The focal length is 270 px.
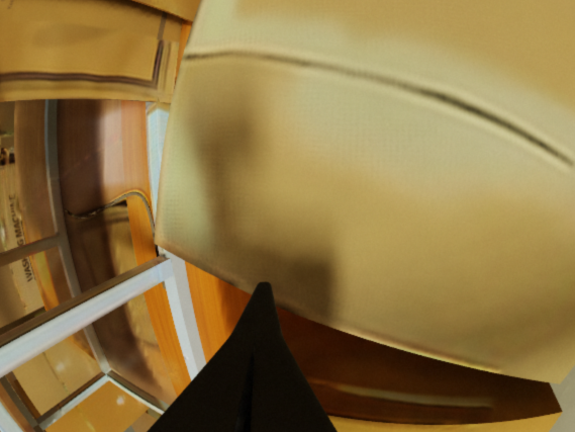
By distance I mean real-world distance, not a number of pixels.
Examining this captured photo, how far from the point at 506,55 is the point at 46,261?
1.090m

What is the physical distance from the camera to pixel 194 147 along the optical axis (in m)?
0.145

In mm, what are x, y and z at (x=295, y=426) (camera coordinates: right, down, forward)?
(2, 43, 43)

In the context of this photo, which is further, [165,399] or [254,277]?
[165,399]

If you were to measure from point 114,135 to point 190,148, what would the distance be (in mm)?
355

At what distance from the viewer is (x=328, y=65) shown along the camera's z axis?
112 mm

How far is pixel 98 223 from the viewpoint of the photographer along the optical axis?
0.452m

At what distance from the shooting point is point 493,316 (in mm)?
104

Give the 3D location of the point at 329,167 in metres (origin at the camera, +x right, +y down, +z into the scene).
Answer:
(0.020, -0.023, 0.124)

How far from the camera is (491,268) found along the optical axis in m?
0.102

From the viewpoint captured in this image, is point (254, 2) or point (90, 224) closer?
point (254, 2)

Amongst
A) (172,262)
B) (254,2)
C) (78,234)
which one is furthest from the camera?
(78,234)

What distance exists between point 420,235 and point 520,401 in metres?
0.153

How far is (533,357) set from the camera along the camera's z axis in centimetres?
9.7

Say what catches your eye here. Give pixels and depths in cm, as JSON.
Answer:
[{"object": "white metal shelf rack", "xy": [33, 330], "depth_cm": 15.6}]

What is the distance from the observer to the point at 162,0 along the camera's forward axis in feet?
0.755

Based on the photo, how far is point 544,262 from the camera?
0.090m

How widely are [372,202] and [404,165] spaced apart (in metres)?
0.023
